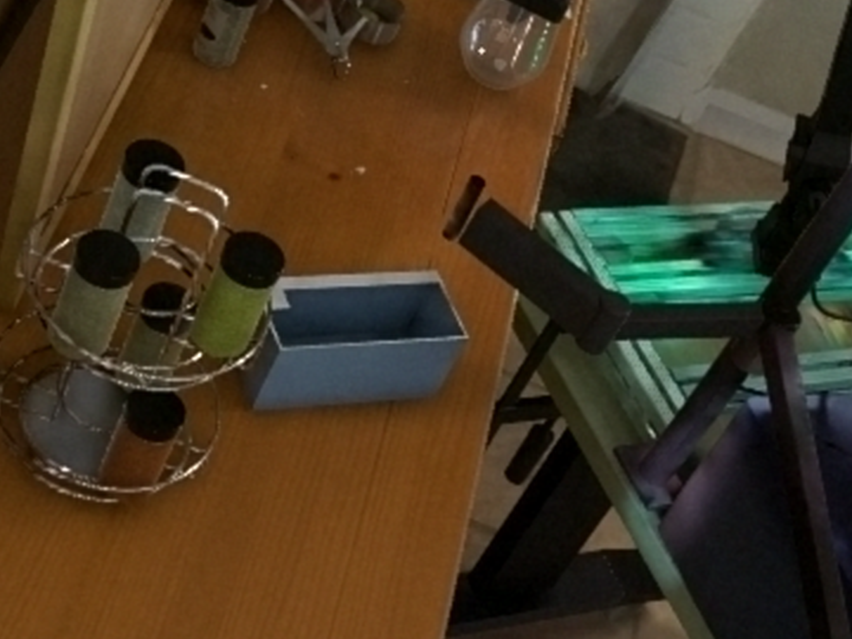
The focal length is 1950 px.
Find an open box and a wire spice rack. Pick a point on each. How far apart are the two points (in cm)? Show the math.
Open box: pixel (320, 318), depth ≈ 158.8 cm
Wire spice rack: pixel (74, 453), depth ≈ 144.4 cm
Offset in the image plane ≈ 21.0 cm
Depth offset = 158.8 − 144.4 = 14.4 cm
Total distance = √(offset in the image plane² + depth offset²) = √(21.0² + 14.4²) = 25.5 cm
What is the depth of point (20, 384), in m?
1.480
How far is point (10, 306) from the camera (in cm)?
151.7
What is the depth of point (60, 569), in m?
1.378
